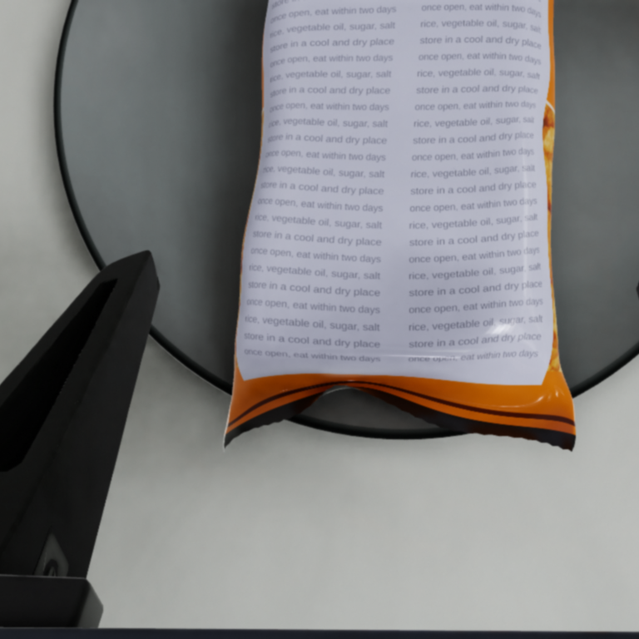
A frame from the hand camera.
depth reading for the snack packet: 176 mm.
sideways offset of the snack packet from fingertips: Left by 8 mm.
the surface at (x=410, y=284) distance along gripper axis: 36 mm.
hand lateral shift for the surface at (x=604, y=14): Right by 75 mm.
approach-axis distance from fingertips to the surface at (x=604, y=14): 139 mm.
